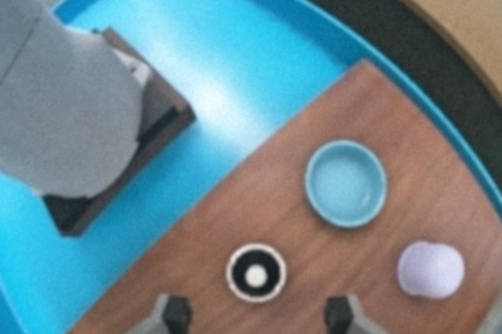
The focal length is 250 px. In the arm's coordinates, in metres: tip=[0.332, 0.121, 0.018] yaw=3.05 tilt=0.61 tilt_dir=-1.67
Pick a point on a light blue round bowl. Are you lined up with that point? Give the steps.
Light blue round bowl: at (344, 185)
Spot straight below the gripper: (258, 285)
Offset right in the picture ≈ 0.077 m
Offset up in the picture ≈ 0.078 m
Picture right, in the arm's axes = (cos(yaw), sin(yaw)) = (cos(3.05), sin(3.05)) = (-0.996, 0.091)
Picture up, in the arm's axes = (-sin(yaw), cos(yaw)) = (-0.091, -0.996)
Move = offset right × picture right + offset up × picture up = 0.077 × (-0.996, 0.091) + 0.078 × (-0.091, -0.996) = (-0.084, -0.071) m
Target = tip + move = (0.332, 0.121) + (-0.084, -0.071) = (0.248, 0.050) m
Length of the move = √((-0.084)² + (-0.071)²) = 0.110 m
Lined up (within 0.02 m)? 0.110 ≥ 0.02, so no
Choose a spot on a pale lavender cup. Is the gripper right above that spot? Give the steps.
Pale lavender cup: at (422, 267)
Spot straight below the gripper: (258, 285)
Offset right in the picture ≈ 0.134 m
Offset up in the picture ≈ 0.004 m
Picture right, in the arm's axes = (cos(yaw), sin(yaw)) = (cos(3.05), sin(3.05)) = (-0.996, 0.091)
Picture up, in the arm's axes = (-sin(yaw), cos(yaw)) = (-0.091, -0.996)
Move = offset right × picture right + offset up × picture up = 0.134 × (-0.996, 0.091) + 0.004 × (-0.091, -0.996) = (-0.134, 0.008) m
Target = tip + move = (0.332, 0.121) + (-0.134, 0.008) = (0.198, 0.129) m
Length of the move = √((-0.134)² + 0.008²) = 0.134 m
Lined up (within 0.02 m)? 0.134 ≥ 0.02, so no
